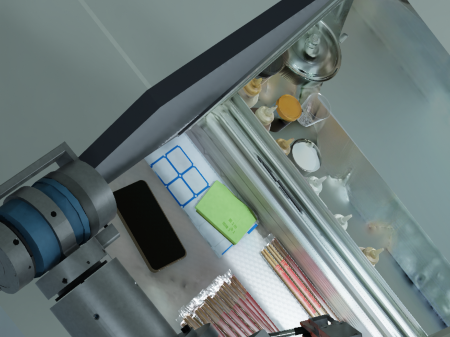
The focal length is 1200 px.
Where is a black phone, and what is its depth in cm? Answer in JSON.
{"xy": [131, 213], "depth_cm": 197.6}
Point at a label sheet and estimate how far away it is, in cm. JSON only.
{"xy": [176, 155], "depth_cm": 207.6}
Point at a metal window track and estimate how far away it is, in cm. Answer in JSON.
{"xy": [304, 213], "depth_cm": 210.1}
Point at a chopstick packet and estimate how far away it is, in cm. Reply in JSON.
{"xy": [288, 268], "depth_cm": 210.8}
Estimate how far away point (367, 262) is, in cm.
213.2
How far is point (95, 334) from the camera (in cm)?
130.2
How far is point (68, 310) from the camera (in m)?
1.304
